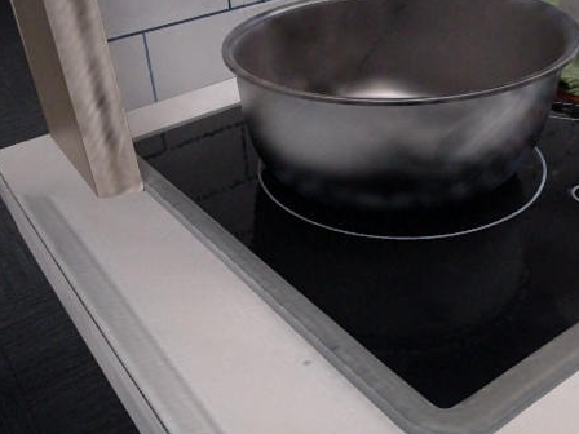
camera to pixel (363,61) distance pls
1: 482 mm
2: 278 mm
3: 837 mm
2
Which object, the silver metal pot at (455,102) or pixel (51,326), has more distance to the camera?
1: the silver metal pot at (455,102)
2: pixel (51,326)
2
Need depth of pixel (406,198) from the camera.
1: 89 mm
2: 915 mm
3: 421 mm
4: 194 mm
4
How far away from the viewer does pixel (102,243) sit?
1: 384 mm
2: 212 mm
2
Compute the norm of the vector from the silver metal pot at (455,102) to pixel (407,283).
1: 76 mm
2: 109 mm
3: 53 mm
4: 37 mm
3
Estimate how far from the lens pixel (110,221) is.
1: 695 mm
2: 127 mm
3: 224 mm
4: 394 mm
3
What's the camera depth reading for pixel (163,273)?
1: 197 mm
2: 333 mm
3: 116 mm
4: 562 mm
1
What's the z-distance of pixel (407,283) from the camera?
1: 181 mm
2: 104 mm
1
